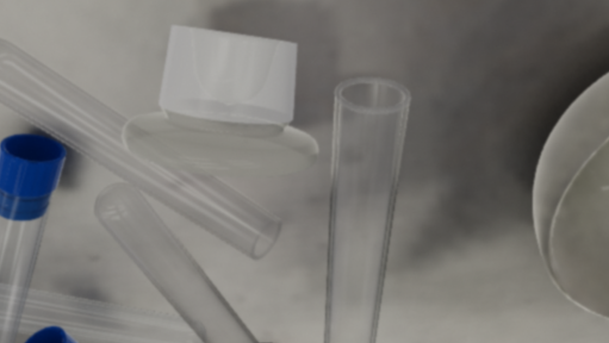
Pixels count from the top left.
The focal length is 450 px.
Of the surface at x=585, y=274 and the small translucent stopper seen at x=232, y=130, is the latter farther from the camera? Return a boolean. false
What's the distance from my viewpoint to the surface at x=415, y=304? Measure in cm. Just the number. 14.0
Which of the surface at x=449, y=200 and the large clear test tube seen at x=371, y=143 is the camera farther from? surface at x=449, y=200
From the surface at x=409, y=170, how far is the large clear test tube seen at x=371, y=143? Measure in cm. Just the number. 2.7
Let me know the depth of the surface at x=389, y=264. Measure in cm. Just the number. 13.0
